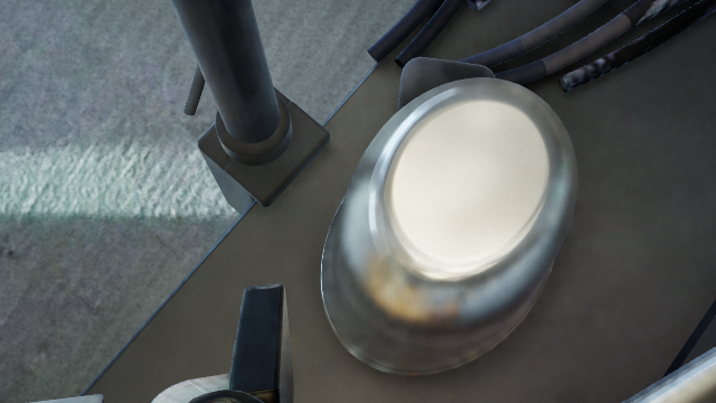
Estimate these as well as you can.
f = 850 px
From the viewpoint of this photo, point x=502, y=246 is 0.23 m away.
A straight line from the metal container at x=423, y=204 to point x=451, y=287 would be 0.02 m long.
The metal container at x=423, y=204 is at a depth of 0.23 m.
